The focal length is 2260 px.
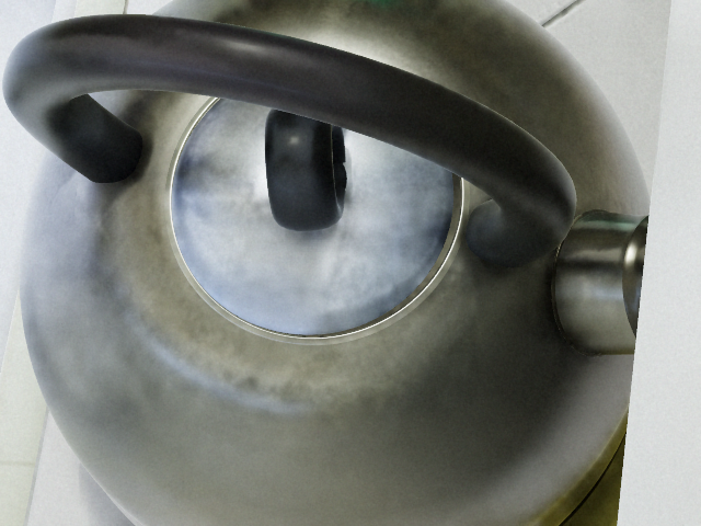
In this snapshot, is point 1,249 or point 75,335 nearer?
point 75,335

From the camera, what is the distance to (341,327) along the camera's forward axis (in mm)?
585

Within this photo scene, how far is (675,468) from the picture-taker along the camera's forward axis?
0.294 m

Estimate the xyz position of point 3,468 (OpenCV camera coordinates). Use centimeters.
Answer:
(-11.0, 6.5, 72.1)

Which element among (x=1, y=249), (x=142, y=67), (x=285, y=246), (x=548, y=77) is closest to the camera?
(x=142, y=67)

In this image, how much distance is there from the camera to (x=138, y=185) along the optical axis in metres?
0.602

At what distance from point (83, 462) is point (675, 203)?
1.113 feet

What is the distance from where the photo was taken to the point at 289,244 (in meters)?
0.584

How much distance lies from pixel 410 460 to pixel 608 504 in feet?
0.402

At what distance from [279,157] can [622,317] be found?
101 mm

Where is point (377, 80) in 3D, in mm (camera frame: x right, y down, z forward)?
(6, -40, 499)

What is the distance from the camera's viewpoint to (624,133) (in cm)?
65.0

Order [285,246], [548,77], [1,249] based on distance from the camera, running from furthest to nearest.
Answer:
[1,249], [548,77], [285,246]

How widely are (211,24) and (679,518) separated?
246 millimetres

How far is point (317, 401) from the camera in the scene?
1.920 feet

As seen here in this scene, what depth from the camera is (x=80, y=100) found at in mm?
572

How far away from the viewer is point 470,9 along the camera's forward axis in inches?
24.66

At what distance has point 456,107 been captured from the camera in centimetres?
50.6

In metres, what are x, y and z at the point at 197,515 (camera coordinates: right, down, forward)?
(-0.042, 0.069, 0.616)

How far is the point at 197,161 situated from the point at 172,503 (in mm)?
95

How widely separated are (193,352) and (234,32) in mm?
118

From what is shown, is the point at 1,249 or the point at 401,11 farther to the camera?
the point at 1,249
